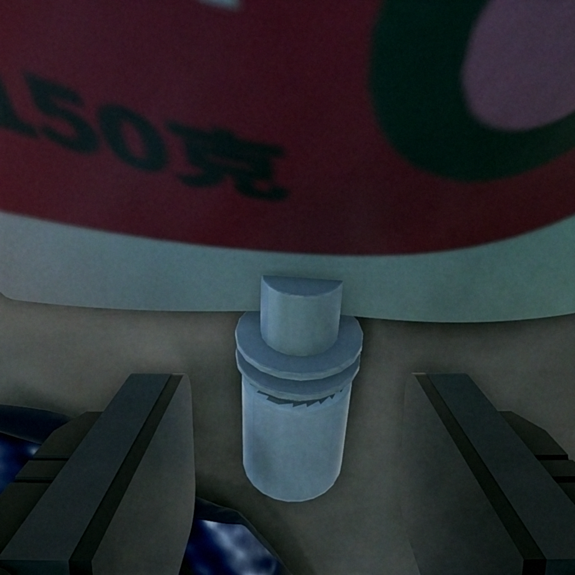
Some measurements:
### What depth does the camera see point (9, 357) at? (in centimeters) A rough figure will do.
It's roughly 9 cm from the lens.

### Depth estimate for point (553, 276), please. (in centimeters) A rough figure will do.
7 cm, roughly.

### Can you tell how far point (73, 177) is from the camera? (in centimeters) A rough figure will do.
Roughly 6 cm from the viewpoint.

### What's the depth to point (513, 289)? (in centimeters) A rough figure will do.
About 7 cm.

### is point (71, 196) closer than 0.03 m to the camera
nope

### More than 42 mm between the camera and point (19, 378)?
yep

